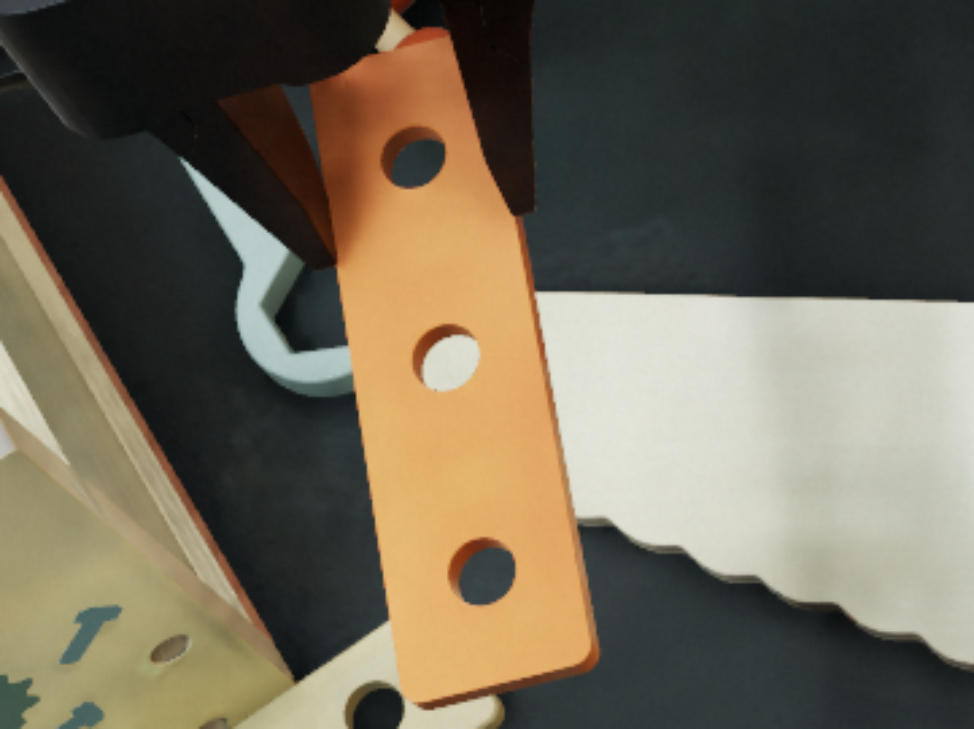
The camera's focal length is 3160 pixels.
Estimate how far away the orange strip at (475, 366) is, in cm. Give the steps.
Real size ≈ 3.1 cm
Edge pixels: (356, 386), (547, 354)
Apparent size = √((547 − 356)² + (386 − 354)²) = 194 px
Distance = focal length × real size / apparent size = 3160 × 3.1 / 194 = 50.5 cm
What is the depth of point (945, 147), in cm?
61.1
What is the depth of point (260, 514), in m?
0.64
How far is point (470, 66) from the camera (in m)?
0.48
